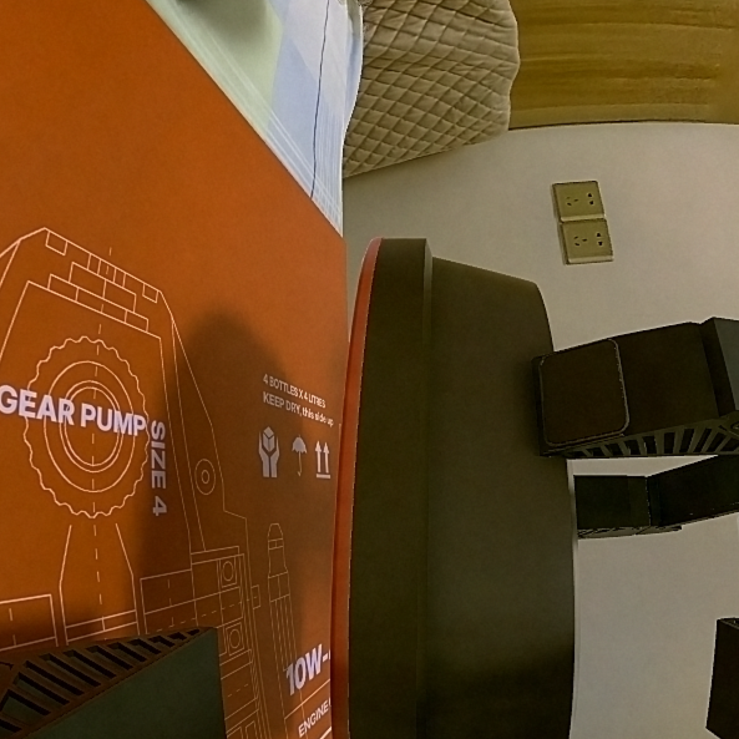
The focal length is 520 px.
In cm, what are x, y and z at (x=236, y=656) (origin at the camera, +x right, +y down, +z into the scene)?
(-6.1, 12.0, 19.3)

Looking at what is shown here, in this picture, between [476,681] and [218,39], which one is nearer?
[476,681]

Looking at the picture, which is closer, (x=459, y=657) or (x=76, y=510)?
(x=459, y=657)

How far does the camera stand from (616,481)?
0.21 meters

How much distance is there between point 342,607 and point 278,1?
15.58 inches

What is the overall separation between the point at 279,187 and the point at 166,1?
136mm

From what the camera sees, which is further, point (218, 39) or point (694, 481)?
point (218, 39)

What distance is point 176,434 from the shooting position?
0.19 m

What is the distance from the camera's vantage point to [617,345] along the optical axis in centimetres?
11.4

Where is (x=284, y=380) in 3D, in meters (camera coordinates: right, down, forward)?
(-0.047, 0.006, 0.287)

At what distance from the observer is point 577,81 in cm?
74.9

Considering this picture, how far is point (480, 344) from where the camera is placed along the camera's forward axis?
0.13 m

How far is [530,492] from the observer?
11.4 cm

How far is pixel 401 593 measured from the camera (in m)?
0.10

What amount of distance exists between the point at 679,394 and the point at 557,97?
2.934ft

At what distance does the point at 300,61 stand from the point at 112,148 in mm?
249

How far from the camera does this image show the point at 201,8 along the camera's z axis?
0.22 m
